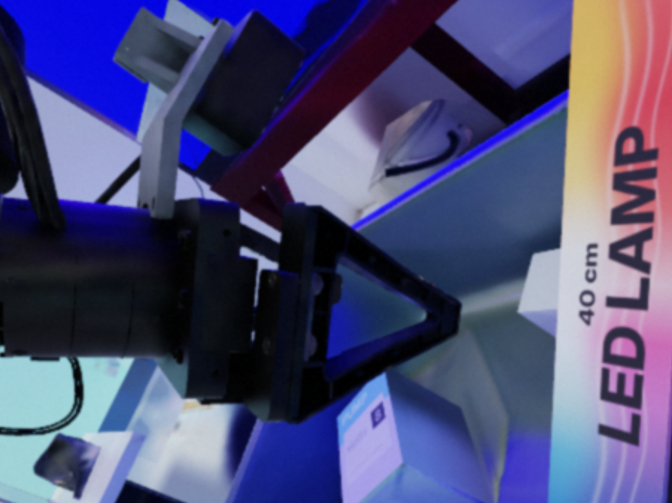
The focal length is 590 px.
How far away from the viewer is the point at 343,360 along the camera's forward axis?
19.6 centimetres

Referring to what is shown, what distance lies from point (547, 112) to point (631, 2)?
0.10 metres

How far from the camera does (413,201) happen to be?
0.56m

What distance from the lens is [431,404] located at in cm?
57.6

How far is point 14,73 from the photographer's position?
0.17 m

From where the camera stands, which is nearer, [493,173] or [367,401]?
[493,173]

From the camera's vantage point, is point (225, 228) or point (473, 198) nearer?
point (225, 228)

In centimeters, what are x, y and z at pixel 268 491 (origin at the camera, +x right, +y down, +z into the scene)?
(-6.9, 24.5, 56.7)

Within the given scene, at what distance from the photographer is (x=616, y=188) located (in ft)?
1.10

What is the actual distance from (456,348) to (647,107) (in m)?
0.40

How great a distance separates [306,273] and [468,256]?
1.439ft

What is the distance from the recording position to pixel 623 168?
0.33m

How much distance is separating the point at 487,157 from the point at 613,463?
253mm

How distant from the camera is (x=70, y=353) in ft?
0.65

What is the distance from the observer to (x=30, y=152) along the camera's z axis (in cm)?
16.9

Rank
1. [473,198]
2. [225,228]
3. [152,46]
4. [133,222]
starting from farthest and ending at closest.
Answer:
[473,198] > [152,46] > [133,222] > [225,228]

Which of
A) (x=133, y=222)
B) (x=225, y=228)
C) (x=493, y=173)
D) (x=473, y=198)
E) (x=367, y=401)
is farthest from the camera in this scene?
(x=367, y=401)

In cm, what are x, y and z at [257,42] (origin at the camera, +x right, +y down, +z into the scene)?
(-2.7, -6.9, 20.6)

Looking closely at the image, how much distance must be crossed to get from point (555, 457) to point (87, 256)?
307mm

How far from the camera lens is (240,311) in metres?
0.19

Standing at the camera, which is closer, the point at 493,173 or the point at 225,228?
the point at 225,228

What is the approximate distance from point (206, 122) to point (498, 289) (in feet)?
1.51

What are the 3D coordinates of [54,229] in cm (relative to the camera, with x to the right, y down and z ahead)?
(-9.1, -0.6, 18.8)
